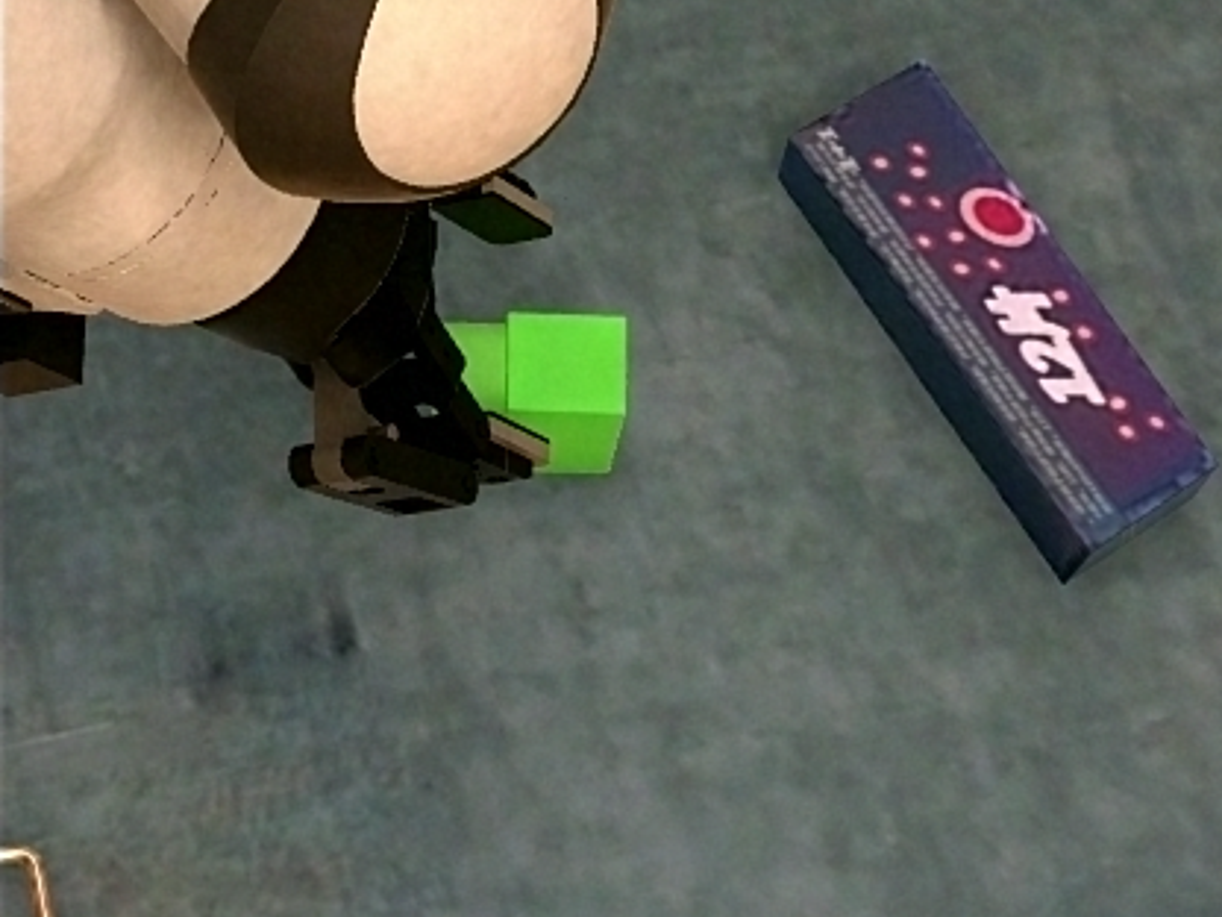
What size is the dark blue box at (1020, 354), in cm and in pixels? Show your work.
Actual size ~ 16.5 cm
Endpoints: (844, 102), (1145, 531)
Size in pixels = sqrt((1145 - 844)**2 + (531 - 102)**2) = 524 px
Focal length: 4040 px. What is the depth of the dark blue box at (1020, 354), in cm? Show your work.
Distance from the camera = focal length * actual size / size in pixels = 4040 * 16.5 / 524 = 127.2 cm
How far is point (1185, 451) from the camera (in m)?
1.253
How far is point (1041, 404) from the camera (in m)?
1.252
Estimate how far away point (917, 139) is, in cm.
127.5
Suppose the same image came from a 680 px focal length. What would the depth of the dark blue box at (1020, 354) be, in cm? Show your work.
Distance from the camera = focal length * actual size / size in pixels = 680 * 16.5 / 524 = 21.4 cm
